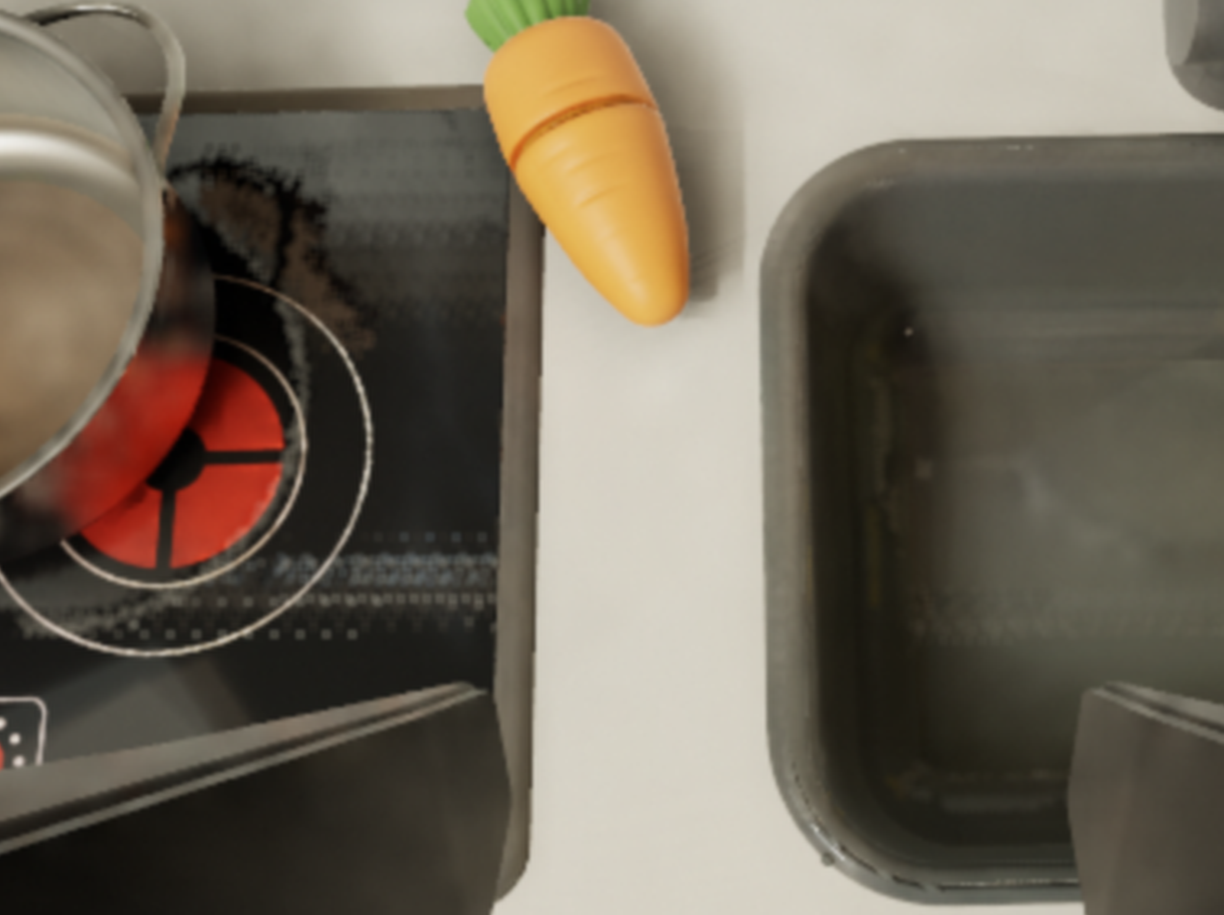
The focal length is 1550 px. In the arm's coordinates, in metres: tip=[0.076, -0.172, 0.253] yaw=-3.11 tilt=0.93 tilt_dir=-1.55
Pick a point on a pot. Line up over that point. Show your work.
Pot: at (11, 293)
Going straight down, the gripper lands at: (797, 835)
Error right in the picture ≈ -0.185 m
Error up in the picture ≈ 0.124 m
Picture right, in the arm's axes = (cos(yaw), sin(yaw)) = (cos(-3.11), sin(-3.11)) = (-1.000, -0.032)
Picture up, in the arm's axes = (-sin(yaw), cos(yaw)) = (0.032, -1.000)
Move = error right × picture right + error up × picture up = -0.185 × (-1.000, -0.032) + 0.124 × (0.032, -1.000) = (0.189, -0.118) m
Target = tip + move = (0.076, -0.172) + (0.189, -0.118) = (0.265, -0.290) m
Length of the move = √(0.189² + (-0.118)²) = 0.223 m
Lined up to begin with (within 0.02 m)? 0.223 ≥ 0.02, so no
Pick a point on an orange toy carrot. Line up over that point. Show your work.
Orange toy carrot: at (628, 222)
Going straight down, the gripper lands at: (797, 835)
Error right in the picture ≈ -0.037 m
Error up in the picture ≈ 0.130 m
Picture right, in the arm's axes = (cos(yaw), sin(yaw)) = (cos(-3.11), sin(-3.11)) = (-1.000, -0.032)
Picture up, in the arm's axes = (-sin(yaw), cos(yaw)) = (0.032, -1.000)
Move = error right × picture right + error up × picture up = -0.037 × (-1.000, -0.032) + 0.130 × (0.032, -1.000) = (0.041, -0.129) m
Target = tip + move = (0.076, -0.172) + (0.041, -0.129) = (0.117, -0.301) m
Length of the move = √(0.041² + (-0.129)²) = 0.135 m
Lined up to begin with (within 0.02 m)? 0.135 ≥ 0.02, so no
